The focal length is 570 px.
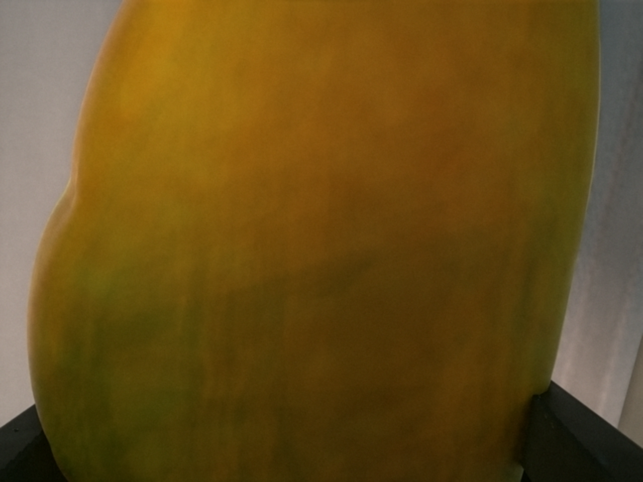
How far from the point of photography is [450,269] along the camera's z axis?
0.058 meters

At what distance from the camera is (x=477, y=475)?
0.225 feet

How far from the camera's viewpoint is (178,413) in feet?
0.177

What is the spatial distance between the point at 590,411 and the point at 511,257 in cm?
2.2

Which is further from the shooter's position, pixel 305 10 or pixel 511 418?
pixel 511 418

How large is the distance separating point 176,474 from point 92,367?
1.4 centimetres

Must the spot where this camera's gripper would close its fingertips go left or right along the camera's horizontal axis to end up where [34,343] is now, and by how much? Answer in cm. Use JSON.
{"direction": "left", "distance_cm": 2.5}

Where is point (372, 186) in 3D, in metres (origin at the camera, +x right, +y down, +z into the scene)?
(0.005, -0.005, 0.052)

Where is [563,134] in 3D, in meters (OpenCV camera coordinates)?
(0.025, -0.011, 0.058)

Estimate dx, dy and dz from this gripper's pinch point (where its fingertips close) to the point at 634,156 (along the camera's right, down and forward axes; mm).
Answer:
(73, -41, 40)

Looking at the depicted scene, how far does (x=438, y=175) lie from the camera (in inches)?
2.13

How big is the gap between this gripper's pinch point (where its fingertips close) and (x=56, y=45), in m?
0.085

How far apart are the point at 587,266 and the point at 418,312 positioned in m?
0.099

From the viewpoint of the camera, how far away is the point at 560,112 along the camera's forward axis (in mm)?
58

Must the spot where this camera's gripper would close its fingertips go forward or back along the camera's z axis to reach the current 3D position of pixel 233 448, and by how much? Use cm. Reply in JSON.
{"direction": "back", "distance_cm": 3.4}

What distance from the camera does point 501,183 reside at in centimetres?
5.7

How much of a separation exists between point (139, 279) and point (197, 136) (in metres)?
0.014

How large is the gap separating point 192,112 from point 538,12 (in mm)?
33

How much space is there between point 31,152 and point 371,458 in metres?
0.098

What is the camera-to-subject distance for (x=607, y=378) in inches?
5.42

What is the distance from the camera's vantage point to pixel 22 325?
0.424 feet

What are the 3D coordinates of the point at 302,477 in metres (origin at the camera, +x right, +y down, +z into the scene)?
(-0.002, 0.024, 0.059)

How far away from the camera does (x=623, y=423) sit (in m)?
0.156

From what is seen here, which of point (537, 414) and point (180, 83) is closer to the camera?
point (180, 83)
